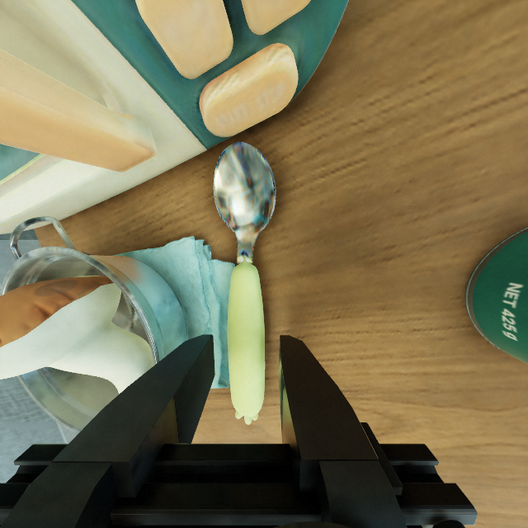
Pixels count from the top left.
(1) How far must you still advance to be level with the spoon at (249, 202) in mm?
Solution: Approximately 10 mm
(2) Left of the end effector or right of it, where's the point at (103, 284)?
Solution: Left
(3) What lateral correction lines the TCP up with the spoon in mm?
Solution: 2 mm to the right
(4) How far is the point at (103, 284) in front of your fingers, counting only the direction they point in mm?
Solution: Approximately 11 mm
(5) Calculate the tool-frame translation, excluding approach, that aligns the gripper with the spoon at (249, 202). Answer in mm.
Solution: 2 mm to the right; 75 mm up
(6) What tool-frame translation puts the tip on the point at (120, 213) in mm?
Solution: 85 mm to the left; 74 mm up; 35 mm forward
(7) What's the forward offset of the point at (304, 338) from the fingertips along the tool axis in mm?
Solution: Approximately 13 mm
